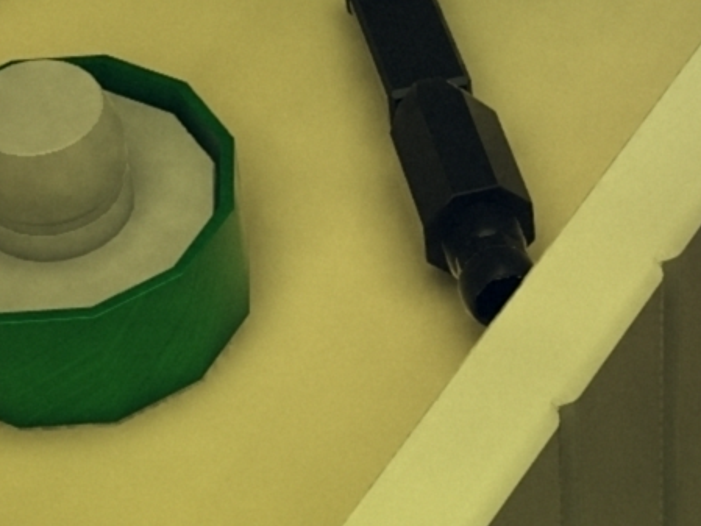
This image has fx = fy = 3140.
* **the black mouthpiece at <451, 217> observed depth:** 55.2 cm
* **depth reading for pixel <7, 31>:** 62.1 cm
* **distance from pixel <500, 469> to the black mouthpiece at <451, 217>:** 16.1 cm
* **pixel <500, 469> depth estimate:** 39.5 cm
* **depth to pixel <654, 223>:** 42.1 cm
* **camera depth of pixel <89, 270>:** 54.4 cm
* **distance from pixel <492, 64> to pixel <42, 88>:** 10.3 cm
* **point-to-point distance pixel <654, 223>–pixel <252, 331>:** 15.5 cm
